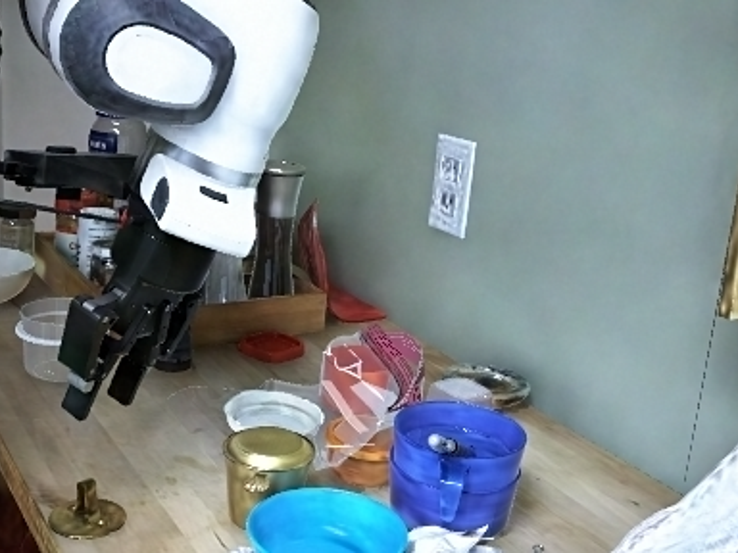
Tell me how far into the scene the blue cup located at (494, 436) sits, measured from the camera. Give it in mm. 854
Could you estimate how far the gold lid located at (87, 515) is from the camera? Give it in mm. 772
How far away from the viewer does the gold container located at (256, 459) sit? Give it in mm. 756
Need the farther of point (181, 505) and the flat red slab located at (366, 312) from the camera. flat red slab located at (366, 312)
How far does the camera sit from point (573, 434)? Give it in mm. 1015
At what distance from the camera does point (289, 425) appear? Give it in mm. 962
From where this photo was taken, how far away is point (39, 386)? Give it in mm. 1000
